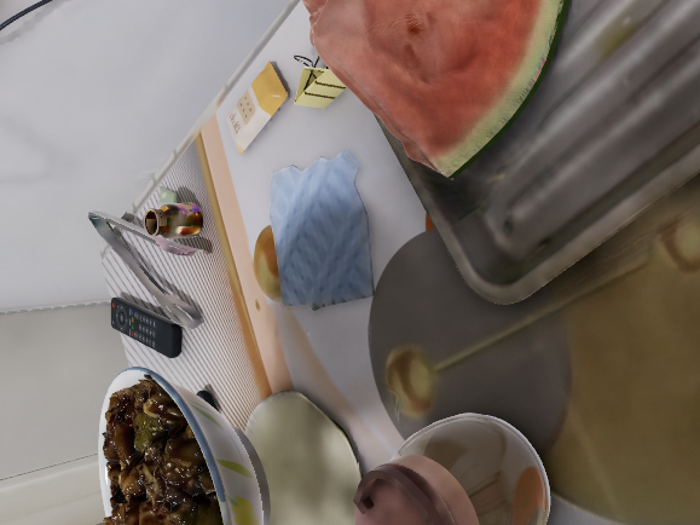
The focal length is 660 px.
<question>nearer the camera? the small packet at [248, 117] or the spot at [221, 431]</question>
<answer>the spot at [221, 431]</answer>
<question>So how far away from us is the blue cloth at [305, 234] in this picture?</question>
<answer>62 centimetres</answer>
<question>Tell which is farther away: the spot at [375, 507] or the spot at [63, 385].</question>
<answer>the spot at [63, 385]</answer>
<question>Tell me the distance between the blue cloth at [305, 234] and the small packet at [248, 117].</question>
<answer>13 centimetres</answer>
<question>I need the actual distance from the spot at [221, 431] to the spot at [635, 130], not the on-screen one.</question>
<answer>30 centimetres</answer>
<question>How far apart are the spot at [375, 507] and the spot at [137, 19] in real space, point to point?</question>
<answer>60 centimetres</answer>
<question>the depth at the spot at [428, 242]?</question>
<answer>51 centimetres</answer>
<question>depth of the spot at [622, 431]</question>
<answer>40 centimetres</answer>
